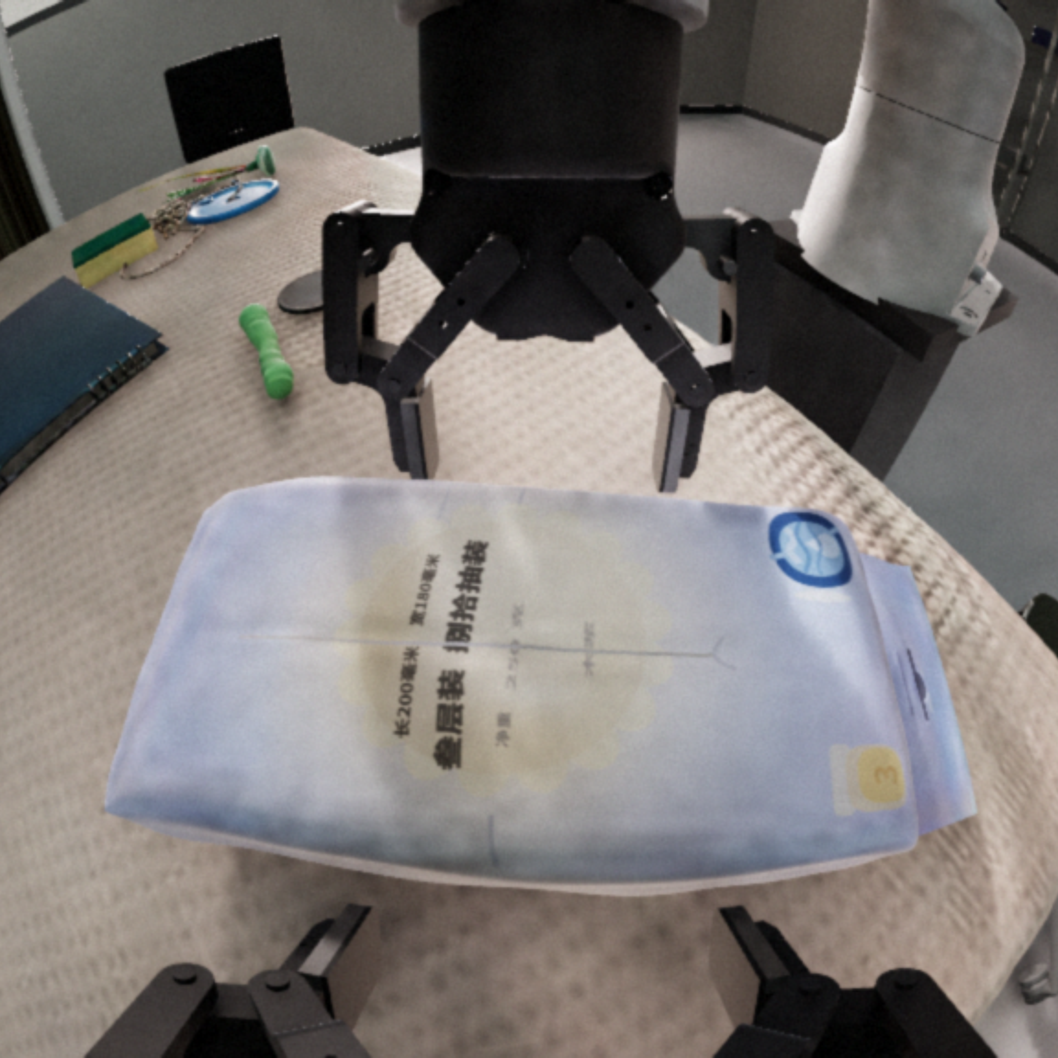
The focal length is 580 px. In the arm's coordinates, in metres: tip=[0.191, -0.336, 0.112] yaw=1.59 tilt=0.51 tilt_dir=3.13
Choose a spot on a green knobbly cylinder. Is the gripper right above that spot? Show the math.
Green knobbly cylinder: at (281, 377)
Spot straight below the gripper: (545, 931)
Error right in the picture: about -0.140 m
Error up in the picture: about 0.240 m
Picture right, in the arm's axes = (cos(yaw), sin(yaw)) = (cos(1.59), sin(1.59)) = (-0.019, 1.000)
Picture up, in the arm's axes = (-sin(yaw), cos(yaw)) = (-1.000, -0.019)
Move = error right * picture right + error up * picture up = -0.140 * (-0.019, 1.000) + 0.240 * (-1.000, -0.019) = (-0.237, -0.145) m
Goal = tip + move = (0.191, -0.336) + (-0.237, -0.145) = (-0.046, -0.481) m
Distance to move = sqrt((-0.237)^2 + (-0.145)^2) = 0.278 m
Lined up (within 0.02 m)? 0.278 >= 0.02, so no
